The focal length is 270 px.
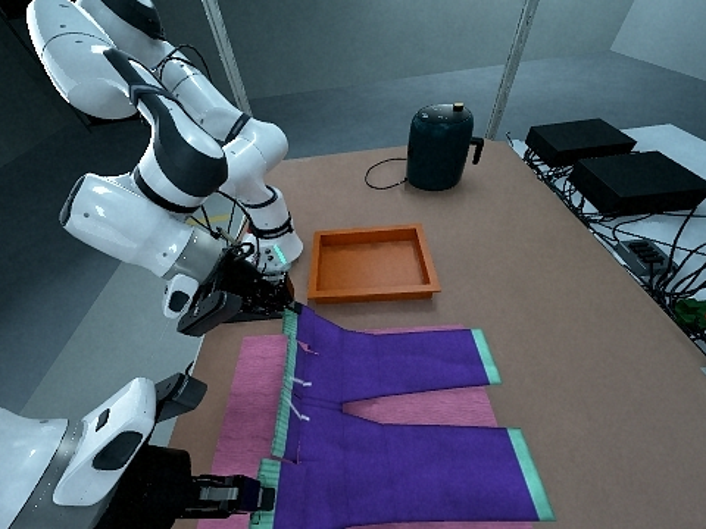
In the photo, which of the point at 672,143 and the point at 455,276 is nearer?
the point at 455,276

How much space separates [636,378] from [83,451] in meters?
0.927

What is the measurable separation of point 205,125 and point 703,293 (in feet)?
4.329

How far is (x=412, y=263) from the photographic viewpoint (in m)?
0.879

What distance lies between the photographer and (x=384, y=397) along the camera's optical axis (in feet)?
1.814

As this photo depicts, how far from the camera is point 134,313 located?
1.728 meters

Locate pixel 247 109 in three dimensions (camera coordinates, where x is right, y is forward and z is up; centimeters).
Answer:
(-46.7, 116.2, 67.4)

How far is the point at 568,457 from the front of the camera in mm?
542

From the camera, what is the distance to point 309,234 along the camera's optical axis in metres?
1.012

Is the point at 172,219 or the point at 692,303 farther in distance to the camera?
the point at 692,303

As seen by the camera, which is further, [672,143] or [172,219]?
[672,143]

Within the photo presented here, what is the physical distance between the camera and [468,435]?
50.1cm

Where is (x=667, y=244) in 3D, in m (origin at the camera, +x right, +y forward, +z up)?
(0.903, 0.853, 0.057)

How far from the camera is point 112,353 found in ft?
5.072

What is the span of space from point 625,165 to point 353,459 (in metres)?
1.297

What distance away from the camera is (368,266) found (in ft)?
2.895

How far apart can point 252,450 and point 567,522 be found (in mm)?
556
